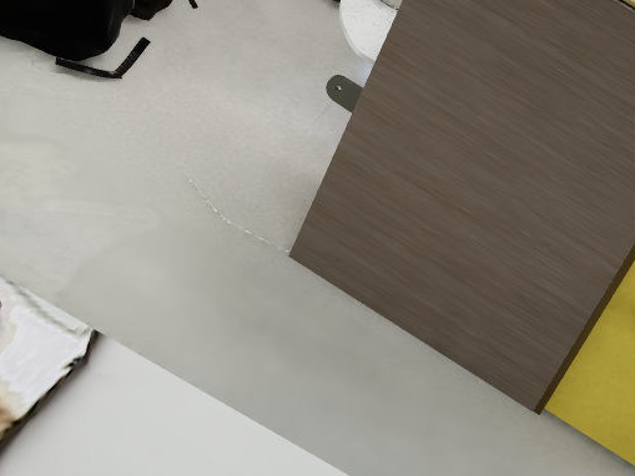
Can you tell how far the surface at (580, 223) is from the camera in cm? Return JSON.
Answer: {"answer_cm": 434}
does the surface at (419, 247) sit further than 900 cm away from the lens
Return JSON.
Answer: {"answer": false}
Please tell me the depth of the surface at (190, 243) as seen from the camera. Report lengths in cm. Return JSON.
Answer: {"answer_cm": 468}
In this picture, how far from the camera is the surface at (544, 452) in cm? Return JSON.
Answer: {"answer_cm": 458}
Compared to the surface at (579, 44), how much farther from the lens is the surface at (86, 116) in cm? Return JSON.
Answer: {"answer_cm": 72}
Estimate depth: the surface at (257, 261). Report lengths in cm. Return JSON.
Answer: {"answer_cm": 470}
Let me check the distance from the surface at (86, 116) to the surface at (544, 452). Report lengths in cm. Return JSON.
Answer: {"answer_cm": 123}
